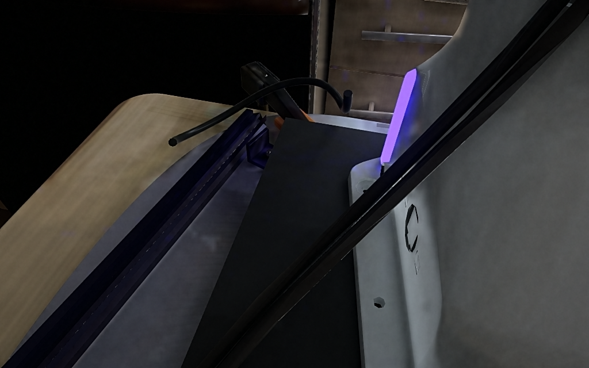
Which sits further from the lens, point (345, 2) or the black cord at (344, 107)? point (345, 2)
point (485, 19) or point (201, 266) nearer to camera point (485, 19)
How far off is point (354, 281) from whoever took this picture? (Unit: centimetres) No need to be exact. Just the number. 21
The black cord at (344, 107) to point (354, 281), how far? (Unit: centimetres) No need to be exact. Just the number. 13
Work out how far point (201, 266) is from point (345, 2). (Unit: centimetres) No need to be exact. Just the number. 47
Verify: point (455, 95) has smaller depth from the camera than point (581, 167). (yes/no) No.
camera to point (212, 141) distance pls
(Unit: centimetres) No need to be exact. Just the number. 35
